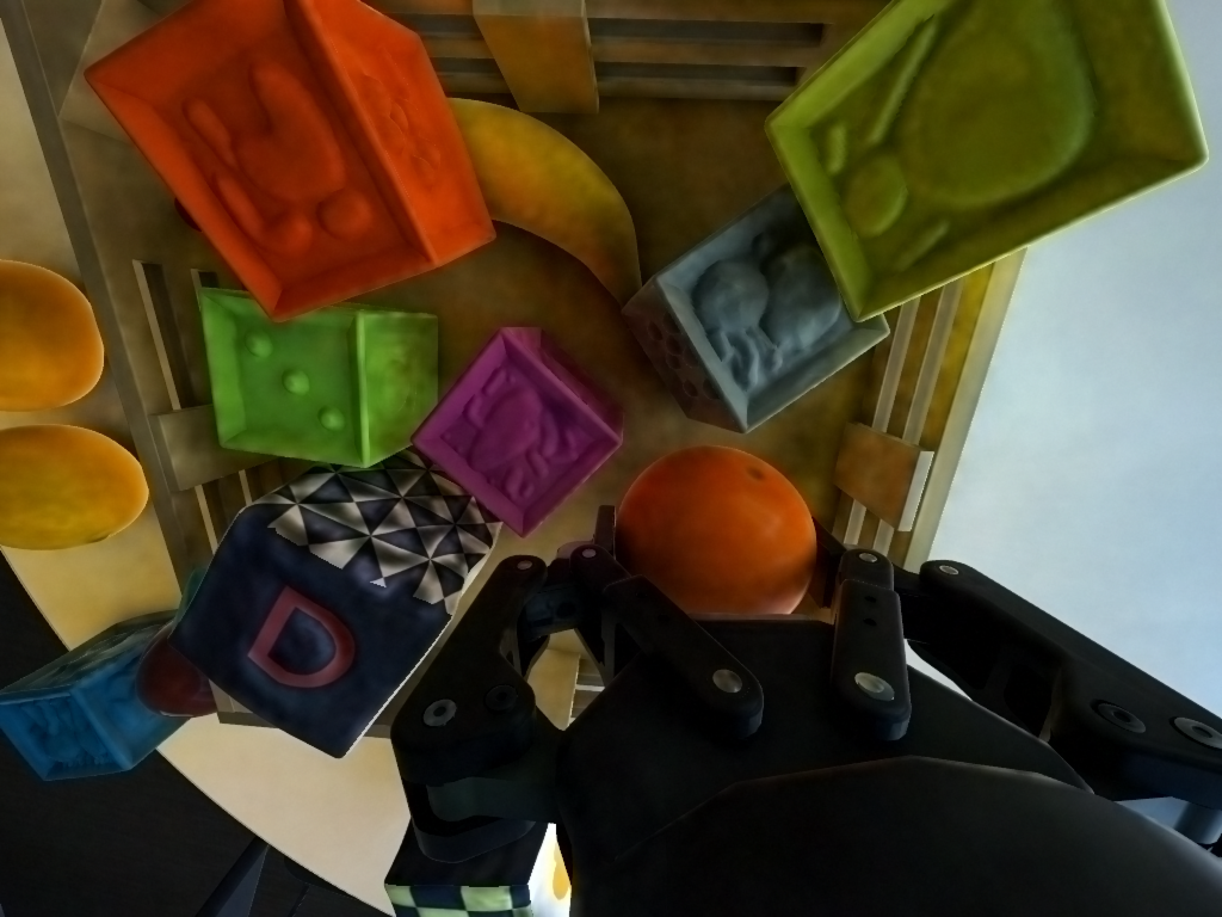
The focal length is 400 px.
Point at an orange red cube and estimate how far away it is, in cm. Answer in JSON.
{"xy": [345, 199], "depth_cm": 9.4}
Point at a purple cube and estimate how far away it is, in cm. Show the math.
Pixel: (517, 399)
Edges: (462, 373), (585, 480)
Span in pixels = √((585 - 462)² + (480 - 373)²) = 163 px
Actual span ≈ 5.4 cm
Depth = focal length · actual span / span in pixels = 400 · 5.4 / 163 = 13.3 cm
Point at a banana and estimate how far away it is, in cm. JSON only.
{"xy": [534, 194], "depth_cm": 13.6}
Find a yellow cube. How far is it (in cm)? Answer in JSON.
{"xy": [1040, 128], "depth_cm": 7.2}
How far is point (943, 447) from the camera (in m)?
0.13
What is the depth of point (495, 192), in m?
0.14
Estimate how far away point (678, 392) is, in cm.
16.7
